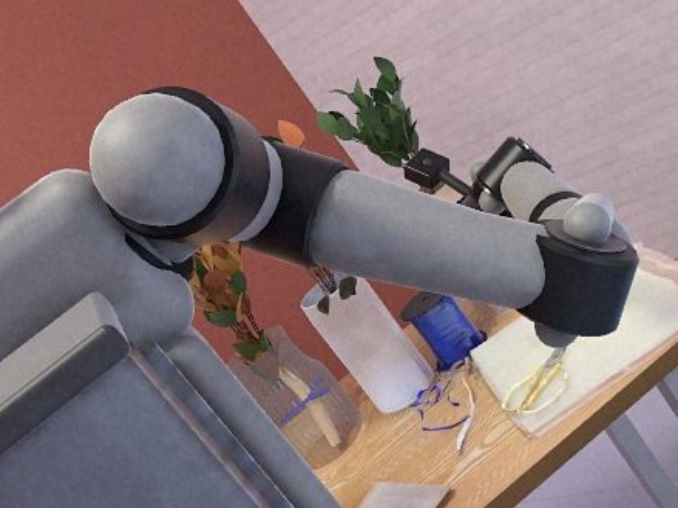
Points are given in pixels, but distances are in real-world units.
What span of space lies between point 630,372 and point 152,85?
1.406m

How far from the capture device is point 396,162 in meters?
1.460

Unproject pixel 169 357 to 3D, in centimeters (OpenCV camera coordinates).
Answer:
(-10.8, 6.6, 63.5)

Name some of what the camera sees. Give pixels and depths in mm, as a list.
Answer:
- blue ribbon spool (439, 332): 1397 mm
- gold scissors (532, 394): 1200 mm
- dark green leafy branches (389, 136): 1447 mm

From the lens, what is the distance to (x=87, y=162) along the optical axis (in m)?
2.026

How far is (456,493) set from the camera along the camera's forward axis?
1.134m

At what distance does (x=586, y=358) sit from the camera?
119.3cm

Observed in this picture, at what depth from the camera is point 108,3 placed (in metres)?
2.177

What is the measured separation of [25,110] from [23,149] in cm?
8.2

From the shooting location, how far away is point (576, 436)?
42.90 inches

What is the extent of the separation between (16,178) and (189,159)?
143.7 cm

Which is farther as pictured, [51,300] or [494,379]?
[494,379]

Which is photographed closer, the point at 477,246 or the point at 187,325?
the point at 187,325

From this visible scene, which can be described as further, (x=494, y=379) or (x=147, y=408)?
(x=494, y=379)

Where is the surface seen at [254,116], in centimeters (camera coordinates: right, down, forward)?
(-20.2, -32.9, 237.7)

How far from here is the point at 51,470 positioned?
0.483 m

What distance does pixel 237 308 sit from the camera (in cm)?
137.2

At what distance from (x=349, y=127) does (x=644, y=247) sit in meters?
0.450
